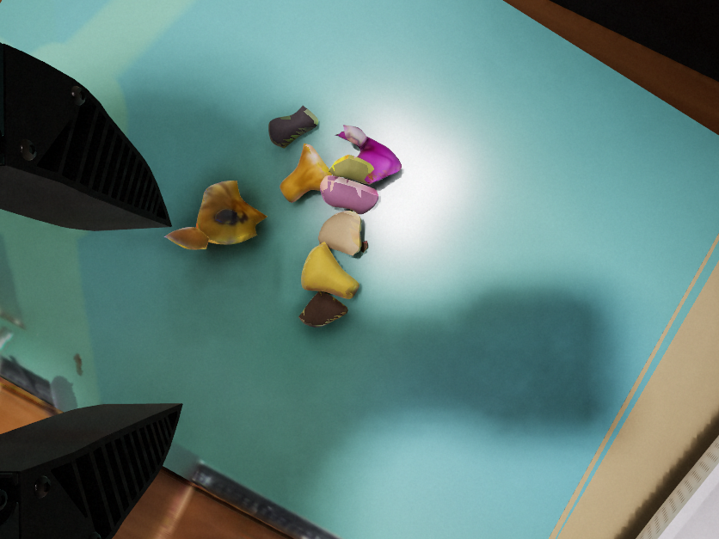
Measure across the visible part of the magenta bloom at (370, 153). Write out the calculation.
Actual size ≈ 2.2 cm
Edge pixels: (352, 126), (386, 177)
Size in pixels = √((386 - 352)² + (177 - 126)²) = 61 px
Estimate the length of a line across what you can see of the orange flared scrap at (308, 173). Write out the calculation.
Actual size ≈ 2.0 cm
Edge pixels: (292, 202), (319, 155)
Size in pixels = √((319 - 292)² + (202 - 155)²) = 54 px
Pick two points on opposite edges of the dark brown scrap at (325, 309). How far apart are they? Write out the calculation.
Actual size ≈ 1.4 cm
Edge pixels: (313, 327), (334, 298)
Size in pixels = √((334 - 313)² + (327 - 298)²) = 36 px
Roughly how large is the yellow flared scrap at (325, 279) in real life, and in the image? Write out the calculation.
Actual size ≈ 1.9 cm
Edge pixels: (307, 257), (340, 297)
Size in pixels = √((340 - 307)² + (297 - 257)²) = 52 px
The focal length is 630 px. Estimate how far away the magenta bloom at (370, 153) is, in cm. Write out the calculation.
Distance from the camera = focal length · actual size / size in pixels = 630 · 2.2 / 61 = 22.7 cm
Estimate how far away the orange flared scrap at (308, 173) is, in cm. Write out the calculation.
Distance from the camera = focal length · actual size / size in pixels = 630 · 2.0 / 54 = 23.3 cm
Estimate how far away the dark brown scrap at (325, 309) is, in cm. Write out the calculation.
Distance from the camera = focal length · actual size / size in pixels = 630 · 1.4 / 36 = 24.5 cm
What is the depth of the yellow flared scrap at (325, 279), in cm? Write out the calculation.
Distance from the camera = focal length · actual size / size in pixels = 630 · 1.9 / 52 = 23.0 cm
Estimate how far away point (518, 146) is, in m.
0.229
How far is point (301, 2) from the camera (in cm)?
23.3
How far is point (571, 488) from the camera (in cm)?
23.3
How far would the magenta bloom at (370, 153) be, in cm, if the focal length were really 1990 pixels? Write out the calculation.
Distance from the camera = focal length · actual size / size in pixels = 1990 · 2.2 / 61 = 71.8 cm
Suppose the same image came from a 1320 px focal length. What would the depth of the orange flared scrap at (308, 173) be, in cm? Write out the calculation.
Distance from the camera = focal length · actual size / size in pixels = 1320 · 2.0 / 54 = 48.9 cm
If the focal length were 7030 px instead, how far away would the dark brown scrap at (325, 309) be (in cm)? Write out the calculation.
Distance from the camera = focal length · actual size / size in pixels = 7030 · 1.4 / 36 = 273.4 cm
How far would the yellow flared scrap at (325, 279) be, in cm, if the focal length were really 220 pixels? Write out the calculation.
Distance from the camera = focal length · actual size / size in pixels = 220 · 1.9 / 52 = 8.0 cm
